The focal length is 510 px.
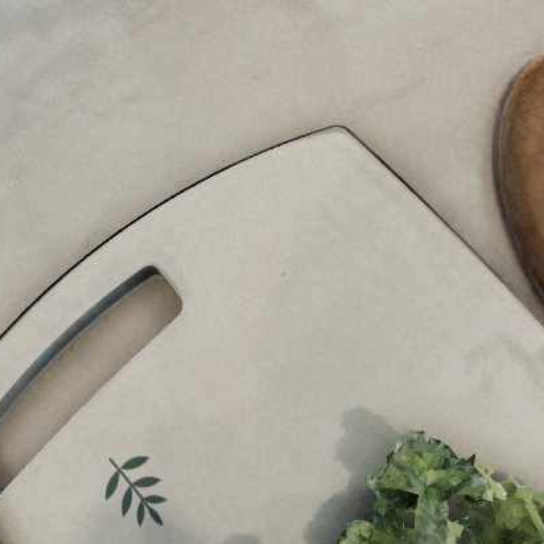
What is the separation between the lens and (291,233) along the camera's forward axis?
0.137m

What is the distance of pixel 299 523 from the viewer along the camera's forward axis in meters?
0.107

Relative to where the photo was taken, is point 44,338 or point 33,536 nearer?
point 33,536

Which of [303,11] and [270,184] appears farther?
[303,11]

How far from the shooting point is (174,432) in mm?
120

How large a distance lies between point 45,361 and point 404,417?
100 millimetres

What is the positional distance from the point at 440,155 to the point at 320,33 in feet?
0.236

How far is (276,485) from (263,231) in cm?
6.5

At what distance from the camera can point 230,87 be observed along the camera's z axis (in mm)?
176

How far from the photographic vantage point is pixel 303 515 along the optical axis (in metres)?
0.108

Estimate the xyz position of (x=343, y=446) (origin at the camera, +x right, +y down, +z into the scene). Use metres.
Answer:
(0.016, 0.040, 0.113)

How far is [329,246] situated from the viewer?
13.4cm

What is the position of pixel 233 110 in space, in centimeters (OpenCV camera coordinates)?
(-1.5, -5.5, 17.1)

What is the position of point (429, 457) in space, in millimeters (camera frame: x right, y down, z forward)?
(27, 32, 81)

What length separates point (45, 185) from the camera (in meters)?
0.169

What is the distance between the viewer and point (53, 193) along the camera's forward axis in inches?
6.58

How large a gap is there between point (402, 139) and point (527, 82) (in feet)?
0.170

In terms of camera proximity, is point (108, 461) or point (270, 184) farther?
point (270, 184)

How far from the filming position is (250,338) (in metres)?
0.127

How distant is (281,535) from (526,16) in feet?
0.707

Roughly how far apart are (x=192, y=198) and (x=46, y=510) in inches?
3.59

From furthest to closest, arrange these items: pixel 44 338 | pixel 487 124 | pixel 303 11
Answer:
pixel 303 11
pixel 487 124
pixel 44 338

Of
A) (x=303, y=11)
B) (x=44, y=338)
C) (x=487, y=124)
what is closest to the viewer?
(x=44, y=338)
